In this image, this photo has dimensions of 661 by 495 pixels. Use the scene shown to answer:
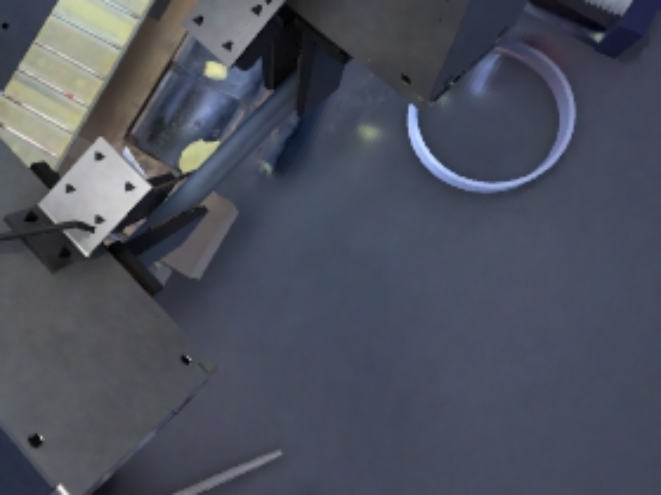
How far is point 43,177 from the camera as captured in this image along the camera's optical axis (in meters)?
0.251

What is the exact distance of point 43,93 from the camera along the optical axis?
37.7cm

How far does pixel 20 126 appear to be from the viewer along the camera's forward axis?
0.375 m

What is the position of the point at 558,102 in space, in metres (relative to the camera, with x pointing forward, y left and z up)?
(0.491, -0.144, 0.097)

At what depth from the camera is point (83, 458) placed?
177 millimetres

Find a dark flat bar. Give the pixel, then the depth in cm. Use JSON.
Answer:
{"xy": [216, 175], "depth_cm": 33.0}

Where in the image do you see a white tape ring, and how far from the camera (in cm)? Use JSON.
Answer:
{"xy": [537, 64], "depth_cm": 48.7}

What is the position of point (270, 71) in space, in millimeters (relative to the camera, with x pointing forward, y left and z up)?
(327, 31, 85)

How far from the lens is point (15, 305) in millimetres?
195

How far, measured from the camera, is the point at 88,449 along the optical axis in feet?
0.590

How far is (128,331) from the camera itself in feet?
0.726

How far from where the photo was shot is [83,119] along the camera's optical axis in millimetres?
381
